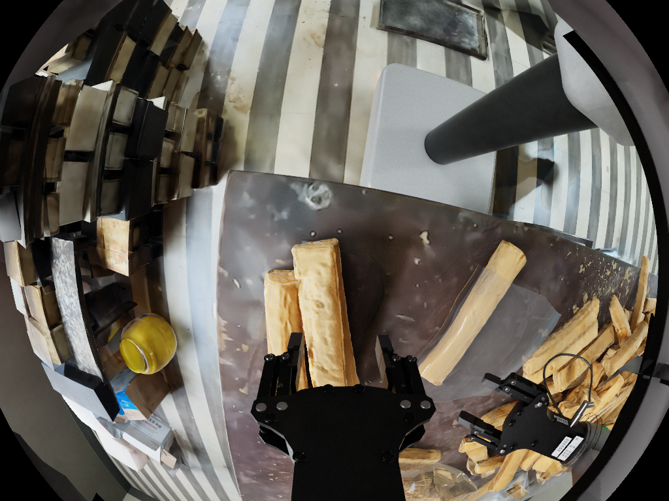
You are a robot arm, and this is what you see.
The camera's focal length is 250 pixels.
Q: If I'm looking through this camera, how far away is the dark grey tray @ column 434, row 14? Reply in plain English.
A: 84.9 centimeters.
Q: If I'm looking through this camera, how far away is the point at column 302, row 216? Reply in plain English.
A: 24.3 centimeters.
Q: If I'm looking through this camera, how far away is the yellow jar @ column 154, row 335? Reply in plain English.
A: 101.3 centimeters.
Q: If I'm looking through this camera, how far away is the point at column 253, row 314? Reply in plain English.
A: 26.2 centimeters.
